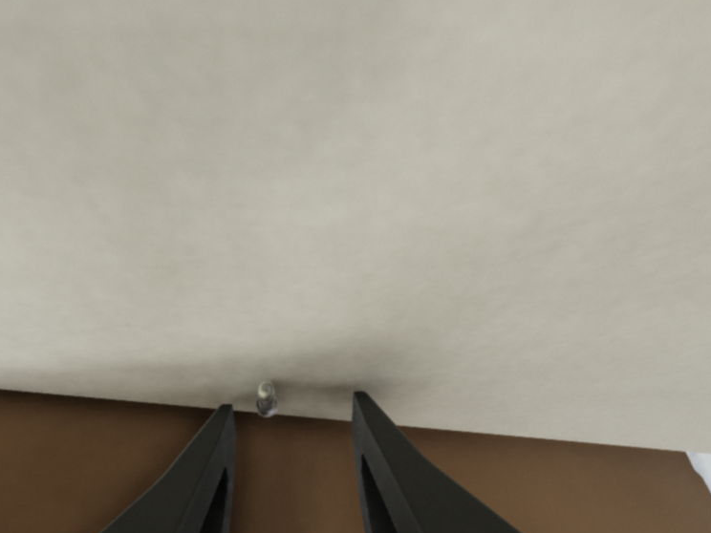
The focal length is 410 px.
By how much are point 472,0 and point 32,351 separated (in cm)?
9.1

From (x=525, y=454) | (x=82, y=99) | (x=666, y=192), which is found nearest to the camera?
(x=82, y=99)

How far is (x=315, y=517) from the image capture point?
122 millimetres

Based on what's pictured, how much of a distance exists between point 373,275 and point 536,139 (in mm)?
29

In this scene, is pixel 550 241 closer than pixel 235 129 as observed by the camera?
No

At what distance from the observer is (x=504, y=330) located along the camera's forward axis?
0.289ft

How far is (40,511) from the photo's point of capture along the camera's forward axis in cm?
8.3

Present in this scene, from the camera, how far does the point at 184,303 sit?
0.07 meters

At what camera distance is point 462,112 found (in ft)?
0.14

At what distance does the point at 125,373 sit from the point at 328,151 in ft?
0.24

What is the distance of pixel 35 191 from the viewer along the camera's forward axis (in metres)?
0.04

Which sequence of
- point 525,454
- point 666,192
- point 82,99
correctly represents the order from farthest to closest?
1. point 525,454
2. point 666,192
3. point 82,99

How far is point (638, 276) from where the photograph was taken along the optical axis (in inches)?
2.98

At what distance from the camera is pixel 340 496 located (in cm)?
13.1

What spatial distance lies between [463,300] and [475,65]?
0.04 m

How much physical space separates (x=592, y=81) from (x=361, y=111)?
2.2 centimetres

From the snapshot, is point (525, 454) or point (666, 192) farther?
point (525, 454)

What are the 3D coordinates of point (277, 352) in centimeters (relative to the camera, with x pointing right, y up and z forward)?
(-1.8, -1.8, 8.6)

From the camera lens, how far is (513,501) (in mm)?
177

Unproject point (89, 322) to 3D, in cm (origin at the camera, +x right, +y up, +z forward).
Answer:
(-4.8, -1.0, 6.7)

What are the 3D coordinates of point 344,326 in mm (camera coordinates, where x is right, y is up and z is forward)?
(-3, -11, 79)
